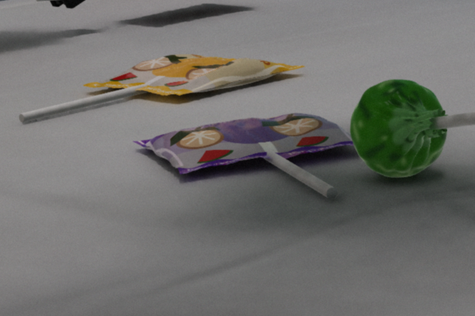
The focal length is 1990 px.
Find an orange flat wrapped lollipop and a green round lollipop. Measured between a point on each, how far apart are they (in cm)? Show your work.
Orange flat wrapped lollipop: at (172, 71), depth ≈ 73.2 cm
Green round lollipop: at (391, 127), depth ≈ 53.0 cm
Gap in the image plane ≈ 5.9 cm
Depth gap = 73.2 − 53.0 = 20.2 cm
Straight-line distance = √(gap in the image plane² + depth gap²) = √(5.9² + 20.2²) = 21.0 cm
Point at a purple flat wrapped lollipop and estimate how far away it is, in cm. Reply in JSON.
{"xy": [234, 133], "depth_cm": 59.3}
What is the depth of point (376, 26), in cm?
84.5
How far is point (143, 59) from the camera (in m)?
0.818
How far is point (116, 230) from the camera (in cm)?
51.5
